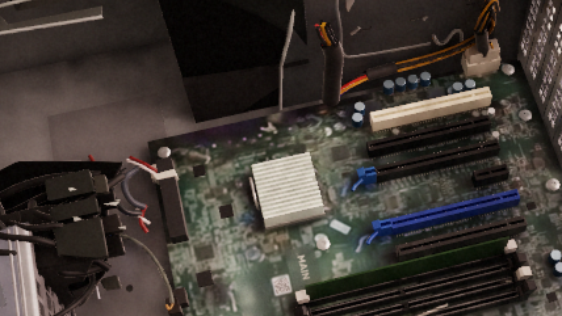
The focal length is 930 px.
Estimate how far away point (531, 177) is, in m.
0.646
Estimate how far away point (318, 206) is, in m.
0.615
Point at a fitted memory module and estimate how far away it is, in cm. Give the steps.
Pixel: (355, 285)
Edges: (305, 293), (506, 244)
Span in the image = √((506 - 305)² + (293 - 244)²) = 207 px
Physical span ≈ 13.2 cm
Depth = focal length · physical span / span in the image = 930 · 13.2 / 207 = 59.3 cm
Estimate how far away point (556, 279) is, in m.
0.615
